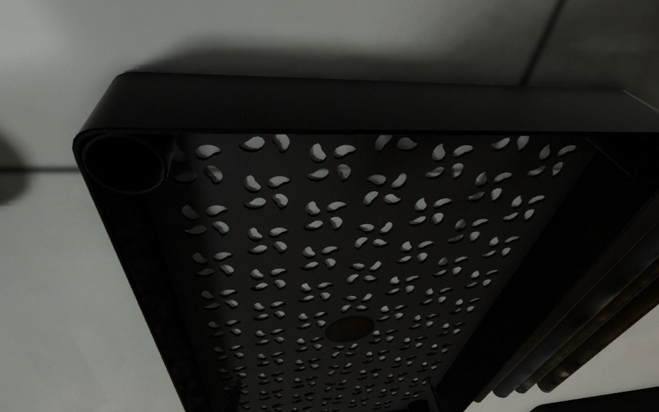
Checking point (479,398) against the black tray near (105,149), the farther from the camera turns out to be point (479,398).
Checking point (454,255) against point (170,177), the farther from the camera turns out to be point (454,255).
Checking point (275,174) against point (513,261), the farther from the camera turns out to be point (513,261).
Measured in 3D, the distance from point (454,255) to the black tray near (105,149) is 18.5 centimeters.
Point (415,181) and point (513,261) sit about 10.8 centimeters from each other.
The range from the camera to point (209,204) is 16.8 centimeters.
